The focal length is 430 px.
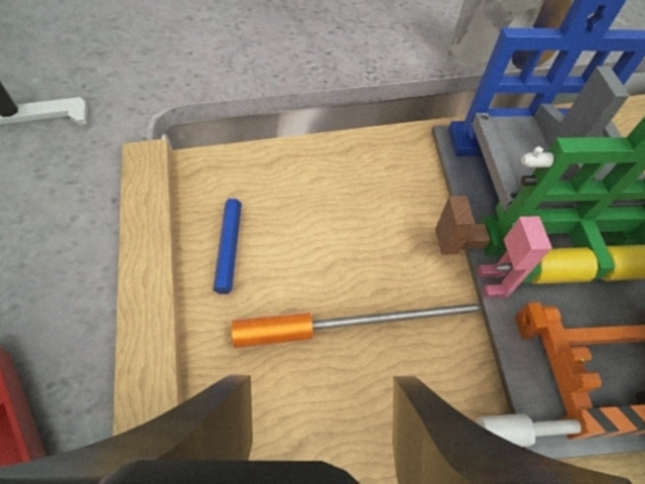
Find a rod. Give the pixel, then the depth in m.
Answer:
(269, 331), 0.259 m

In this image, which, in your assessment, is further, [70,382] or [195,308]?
[195,308]

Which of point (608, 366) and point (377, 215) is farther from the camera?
point (377, 215)

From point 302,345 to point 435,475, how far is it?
20.4cm

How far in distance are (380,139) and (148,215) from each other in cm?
19.7

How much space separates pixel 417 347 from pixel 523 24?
0.850ft

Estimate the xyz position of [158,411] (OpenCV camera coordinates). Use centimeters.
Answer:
(-8.8, 9.1, 23.7)

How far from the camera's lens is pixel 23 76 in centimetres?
38.8

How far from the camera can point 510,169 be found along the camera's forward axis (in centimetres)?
29.5

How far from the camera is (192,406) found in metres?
0.094

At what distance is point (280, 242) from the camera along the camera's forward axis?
1.027ft

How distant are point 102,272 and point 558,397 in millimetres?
294

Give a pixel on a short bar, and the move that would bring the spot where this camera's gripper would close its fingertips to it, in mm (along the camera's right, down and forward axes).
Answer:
(225, 271), offset (-63, -28, 165)

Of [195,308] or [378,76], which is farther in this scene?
[378,76]

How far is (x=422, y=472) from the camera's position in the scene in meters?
0.084

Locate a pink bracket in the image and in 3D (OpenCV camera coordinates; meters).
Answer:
(521, 236), at (0.114, -0.003, 0.243)

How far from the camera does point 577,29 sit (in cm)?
27.5

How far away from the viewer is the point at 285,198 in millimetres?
335

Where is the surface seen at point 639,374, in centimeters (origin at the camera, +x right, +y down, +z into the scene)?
(19.6, 8.2, 26.0)

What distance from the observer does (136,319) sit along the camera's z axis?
0.265 m

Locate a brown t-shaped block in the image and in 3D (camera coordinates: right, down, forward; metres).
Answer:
(453, 223), at (0.083, -0.012, 0.272)
